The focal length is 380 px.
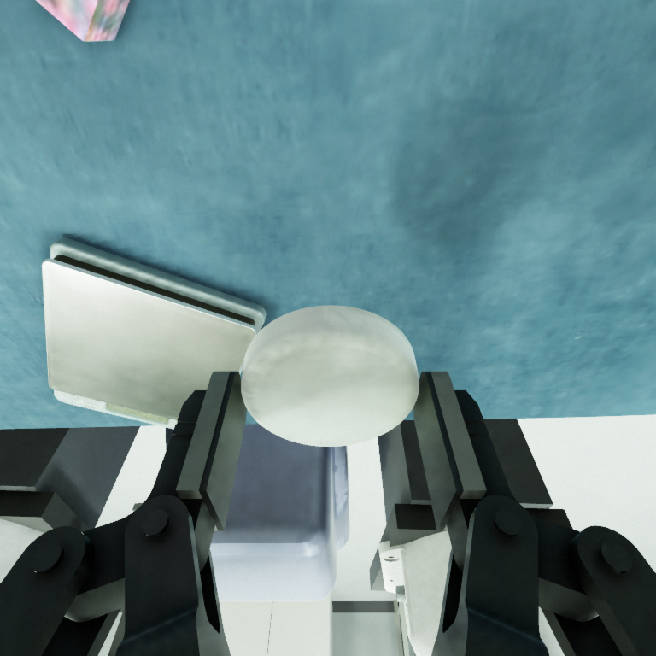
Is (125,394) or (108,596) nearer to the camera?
(108,596)

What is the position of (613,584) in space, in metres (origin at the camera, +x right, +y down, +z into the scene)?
(0.051, 0.046, 0.068)

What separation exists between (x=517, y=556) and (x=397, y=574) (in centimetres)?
43.8

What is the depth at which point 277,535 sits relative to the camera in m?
0.392

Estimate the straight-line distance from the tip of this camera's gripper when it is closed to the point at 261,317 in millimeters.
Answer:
98

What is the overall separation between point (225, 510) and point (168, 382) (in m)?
0.144

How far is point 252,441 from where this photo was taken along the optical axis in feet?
1.552

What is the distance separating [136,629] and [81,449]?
0.450m

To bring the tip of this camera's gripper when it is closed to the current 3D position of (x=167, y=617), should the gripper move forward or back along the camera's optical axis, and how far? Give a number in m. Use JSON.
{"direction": "back", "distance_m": 0.051}

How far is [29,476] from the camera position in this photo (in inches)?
14.38

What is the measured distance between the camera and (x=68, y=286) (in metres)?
0.178

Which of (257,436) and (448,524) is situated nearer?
(448,524)

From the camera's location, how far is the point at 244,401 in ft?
0.379

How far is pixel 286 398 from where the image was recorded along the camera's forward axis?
11.3 centimetres

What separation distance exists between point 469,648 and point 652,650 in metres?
0.031

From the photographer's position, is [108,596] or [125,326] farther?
[125,326]

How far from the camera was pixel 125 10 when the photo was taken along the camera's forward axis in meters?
0.124

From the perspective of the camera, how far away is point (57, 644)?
0.252 ft

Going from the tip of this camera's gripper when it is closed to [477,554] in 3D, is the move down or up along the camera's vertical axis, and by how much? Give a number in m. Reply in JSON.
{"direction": "down", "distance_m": 0.022}

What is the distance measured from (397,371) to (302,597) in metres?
0.507

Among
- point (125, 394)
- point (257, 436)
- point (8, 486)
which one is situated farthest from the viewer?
point (257, 436)

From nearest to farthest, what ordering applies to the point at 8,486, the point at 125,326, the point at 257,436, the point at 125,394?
the point at 125,326, the point at 125,394, the point at 8,486, the point at 257,436

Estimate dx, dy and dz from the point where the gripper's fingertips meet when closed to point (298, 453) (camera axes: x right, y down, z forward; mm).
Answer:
(-36, 131, 342)

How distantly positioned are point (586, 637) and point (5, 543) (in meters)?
0.462

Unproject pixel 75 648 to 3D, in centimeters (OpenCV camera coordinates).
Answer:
(-5.1, 6.5, 7.6)

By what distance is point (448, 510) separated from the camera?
89 millimetres

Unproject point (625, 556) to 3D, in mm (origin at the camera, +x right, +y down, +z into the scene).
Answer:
(55, 42, 70)
